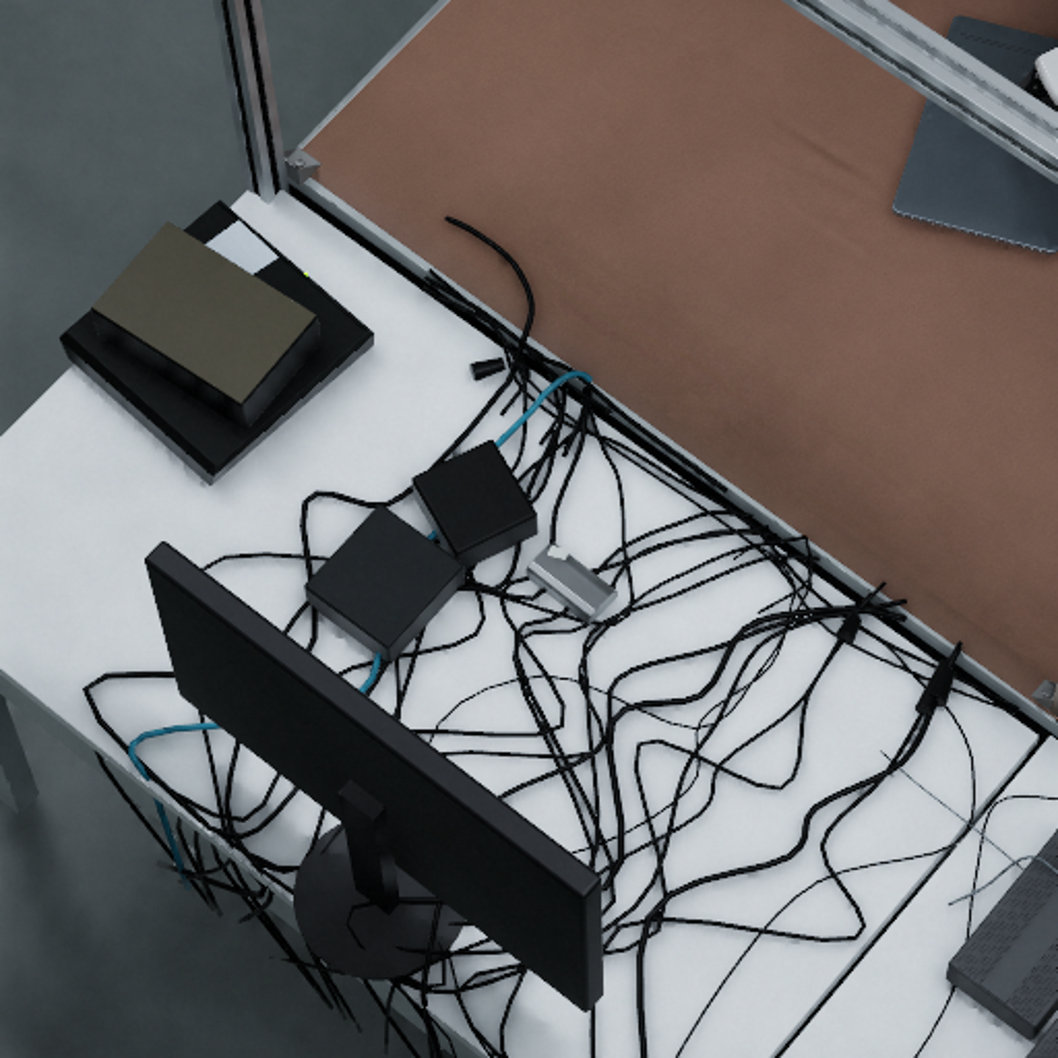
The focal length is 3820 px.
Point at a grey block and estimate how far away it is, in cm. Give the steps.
Position in the image: (561, 579)
Endpoints: (537, 556), (605, 611)
Span in the image = sqrt((605 - 537)^2 + (611 - 556)^2) = 87 px
Physical span: about 10.4 cm
Depth = focal length * physical span / span in the image = 3820 * 10.4 / 87 = 456.6 cm
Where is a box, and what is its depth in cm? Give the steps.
Position in the image: (259, 327)
Endpoints: (122, 270), (291, 379)
Span in the image = sqrt((291 - 122)^2 + (379 - 270)^2) = 201 px
Physical span: about 24.1 cm
Depth = focal length * physical span / span in the image = 3820 * 24.1 / 201 = 458.0 cm
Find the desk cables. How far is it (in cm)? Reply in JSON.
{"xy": [930, 697], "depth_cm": 439.9}
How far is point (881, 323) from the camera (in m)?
4.635
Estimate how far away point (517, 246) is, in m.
4.696
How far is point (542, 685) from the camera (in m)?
4.446
